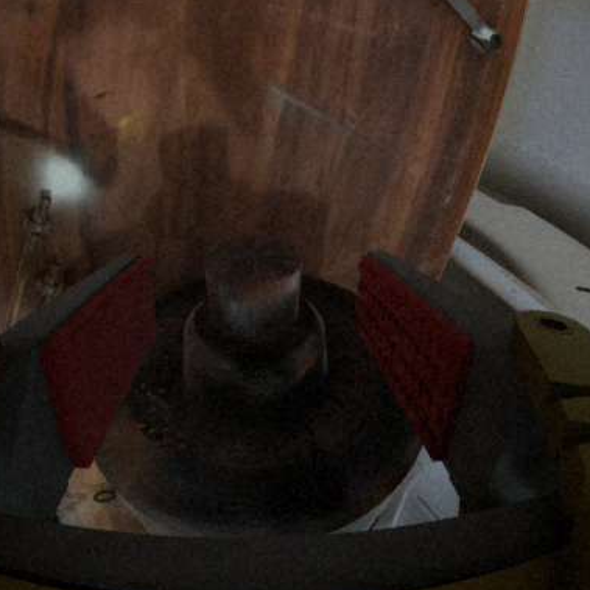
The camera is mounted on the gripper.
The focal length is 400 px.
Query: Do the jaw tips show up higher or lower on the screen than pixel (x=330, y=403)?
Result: higher
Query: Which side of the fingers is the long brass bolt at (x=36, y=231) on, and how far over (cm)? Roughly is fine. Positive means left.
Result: 8
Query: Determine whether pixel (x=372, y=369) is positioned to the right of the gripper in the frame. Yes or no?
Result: yes
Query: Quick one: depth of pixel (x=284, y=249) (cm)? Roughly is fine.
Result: 12
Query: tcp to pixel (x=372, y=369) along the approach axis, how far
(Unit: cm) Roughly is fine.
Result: 2
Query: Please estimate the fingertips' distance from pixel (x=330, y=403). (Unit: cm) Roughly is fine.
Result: 5
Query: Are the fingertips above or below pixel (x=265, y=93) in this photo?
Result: below
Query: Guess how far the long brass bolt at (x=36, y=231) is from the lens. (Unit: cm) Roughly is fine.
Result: 13
